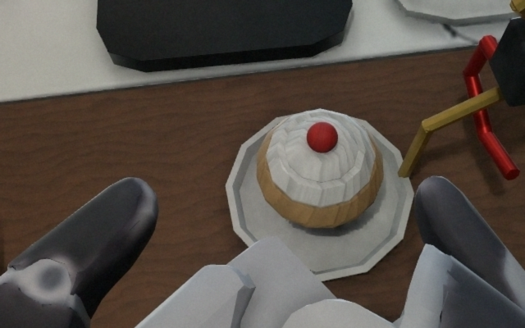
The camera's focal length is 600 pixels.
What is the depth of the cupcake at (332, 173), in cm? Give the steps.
Real size ≈ 4.7 cm
Opposite edges: (261, 144), (378, 192)
Apparent size = sqrt((378 - 261)^2 + (192 - 144)^2) = 126 px
Distance = focal length * real size / apparent size = 600 * 4.7 / 126 = 22.4 cm
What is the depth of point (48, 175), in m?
0.267
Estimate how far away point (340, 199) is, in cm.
21.3
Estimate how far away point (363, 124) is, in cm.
26.2
